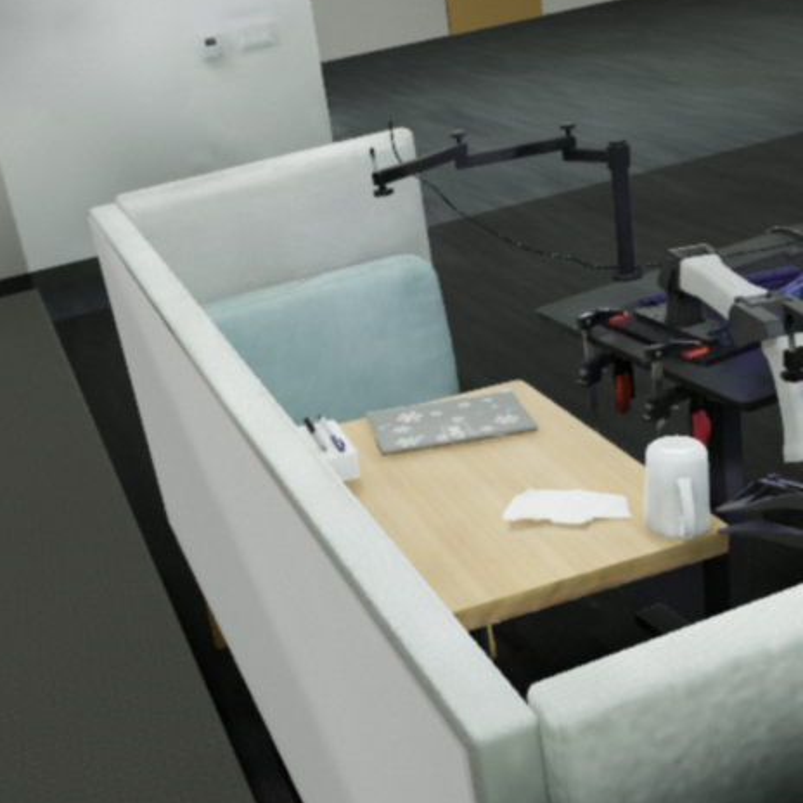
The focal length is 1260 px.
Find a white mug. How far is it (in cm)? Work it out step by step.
Position in the image: (677, 469)
Opposite edges: (677, 436), (677, 539)
Apparent size = 539 - 436 = 103 px
Real size ~ 14.2 cm
Depth = focal length * real size / apparent size = 1260 * 14.2 / 103 = 173.7 cm
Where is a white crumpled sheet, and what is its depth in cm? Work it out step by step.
Position in the image: (573, 506)
Opposite edges: (509, 504), (628, 508)
Apparent size = sqrt((628 - 509)**2 + (508 - 504)**2) = 119 px
Real size ~ 17.2 cm
Depth = focal length * real size / apparent size = 1260 * 17.2 / 119 = 182.1 cm
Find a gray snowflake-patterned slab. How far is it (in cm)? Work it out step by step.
Position in the image: (502, 419)
Opposite edges: (374, 434), (525, 409)
Apparent size = sqrt((525 - 374)**2 + (434 - 409)**2) = 153 px
Real size ~ 26.4 cm
Depth = focal length * real size / apparent size = 1260 * 26.4 / 153 = 217.4 cm
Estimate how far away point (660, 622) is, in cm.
268.2
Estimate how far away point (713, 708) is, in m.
0.94
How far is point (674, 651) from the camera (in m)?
0.95
